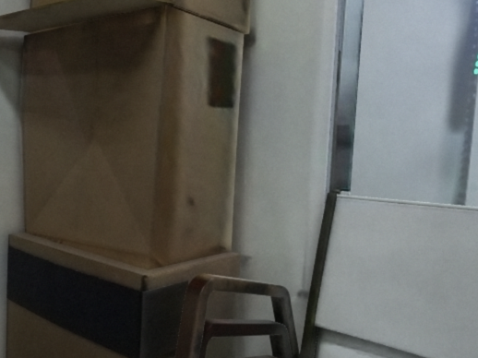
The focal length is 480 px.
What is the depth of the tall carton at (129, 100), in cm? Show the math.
Real size ≈ 54.1 cm
Edge pixels: (120, 261), (135, 11)
Apparent size = √((135 - 120)² + (261 - 11)²) = 250 px
Distance from the camera = focal length · real size / apparent size = 480 · 54.1 / 250 = 103.9 cm
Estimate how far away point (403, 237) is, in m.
0.985
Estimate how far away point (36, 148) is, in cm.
126.9
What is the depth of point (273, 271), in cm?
121.8
